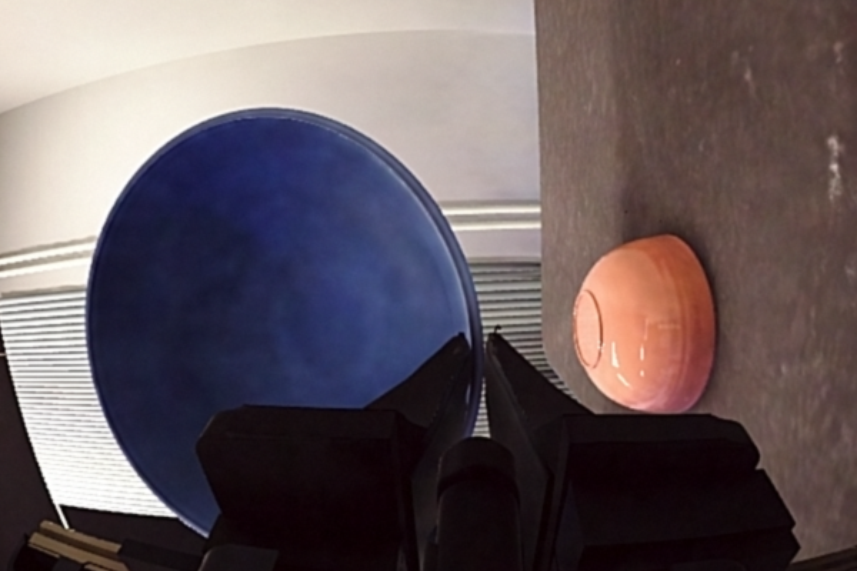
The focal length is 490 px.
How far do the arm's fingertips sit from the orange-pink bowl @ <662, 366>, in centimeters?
22.7 cm
